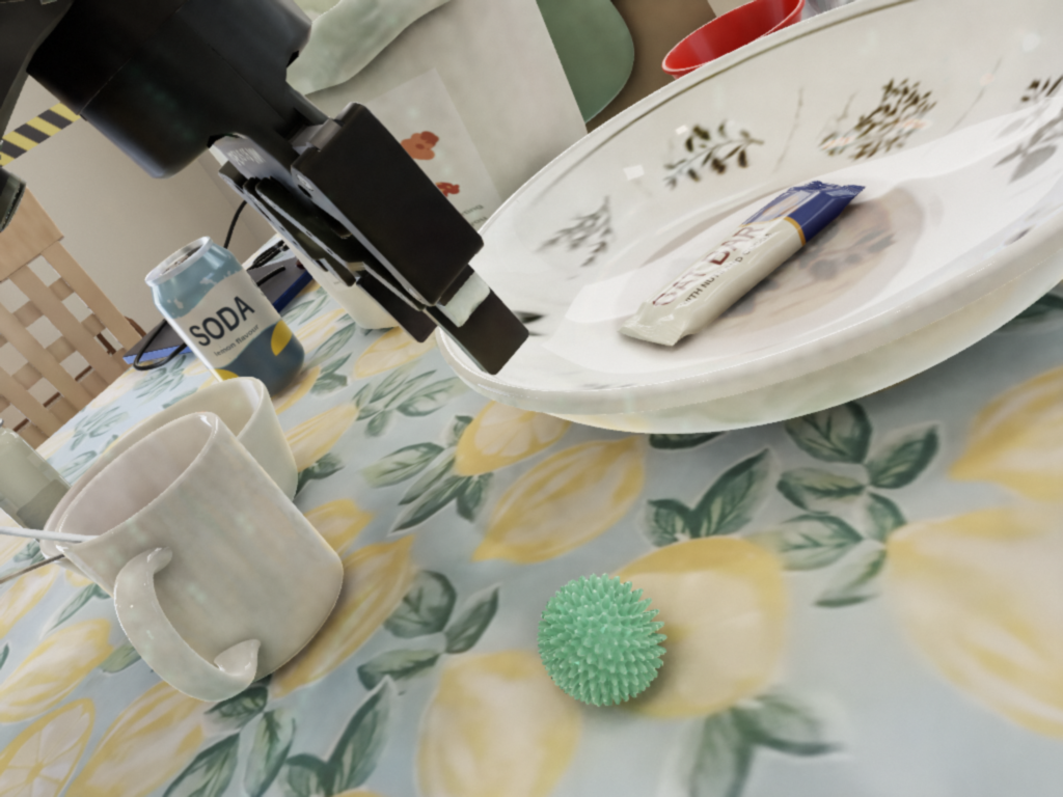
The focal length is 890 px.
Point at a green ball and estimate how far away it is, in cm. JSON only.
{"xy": [598, 660], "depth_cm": 27.2}
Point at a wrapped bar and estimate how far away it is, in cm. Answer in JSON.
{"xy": [719, 292], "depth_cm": 40.9}
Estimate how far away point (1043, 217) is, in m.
0.334
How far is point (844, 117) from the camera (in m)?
0.488
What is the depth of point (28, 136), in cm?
169.4
